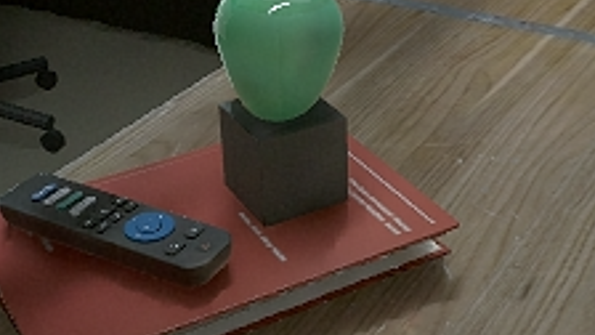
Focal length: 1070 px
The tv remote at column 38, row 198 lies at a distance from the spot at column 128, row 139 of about 185 millimetres.
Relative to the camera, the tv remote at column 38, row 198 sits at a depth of 595 millimetres.
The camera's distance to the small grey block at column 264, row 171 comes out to 580 millimetres.
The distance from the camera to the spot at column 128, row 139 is 775 millimetres.
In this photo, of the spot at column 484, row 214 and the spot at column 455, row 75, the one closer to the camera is the spot at column 484, row 214.
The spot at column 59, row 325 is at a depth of 532 millimetres.
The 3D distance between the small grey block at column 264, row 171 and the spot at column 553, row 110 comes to 298 millimetres.
